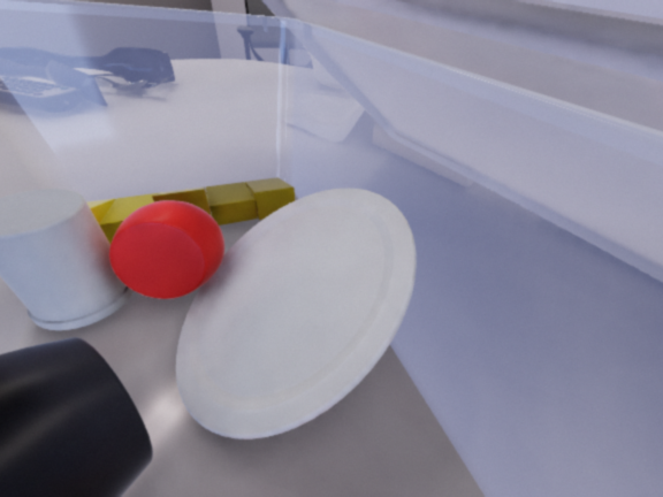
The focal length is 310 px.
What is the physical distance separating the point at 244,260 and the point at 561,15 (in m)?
0.153

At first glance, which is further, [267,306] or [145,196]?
[145,196]

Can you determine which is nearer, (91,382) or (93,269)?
(91,382)

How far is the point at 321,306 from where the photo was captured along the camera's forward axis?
0.117 m

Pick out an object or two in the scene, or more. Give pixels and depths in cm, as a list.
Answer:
- toy plate [286, 334]: 11.8 cm
- yellow block [228, 209]: 21.7 cm
- red rounded toy [157, 239]: 14.7 cm
- toy cup [30, 246]: 13.1 cm

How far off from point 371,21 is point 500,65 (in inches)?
2.66

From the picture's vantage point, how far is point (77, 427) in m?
0.081

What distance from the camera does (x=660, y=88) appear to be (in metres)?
0.069

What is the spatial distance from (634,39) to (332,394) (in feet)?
0.405

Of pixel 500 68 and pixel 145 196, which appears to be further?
pixel 145 196

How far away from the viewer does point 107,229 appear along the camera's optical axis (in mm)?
191

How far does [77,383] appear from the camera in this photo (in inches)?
3.40

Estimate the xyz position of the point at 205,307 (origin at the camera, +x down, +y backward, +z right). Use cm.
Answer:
(2.8, -15.5, -5.8)

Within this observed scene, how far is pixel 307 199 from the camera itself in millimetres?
168

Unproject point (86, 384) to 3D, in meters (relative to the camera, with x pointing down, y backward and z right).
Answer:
(0.035, -0.087, -0.061)

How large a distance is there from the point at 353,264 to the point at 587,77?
0.311ft

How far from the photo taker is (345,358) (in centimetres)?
9.7

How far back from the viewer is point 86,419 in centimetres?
8.3
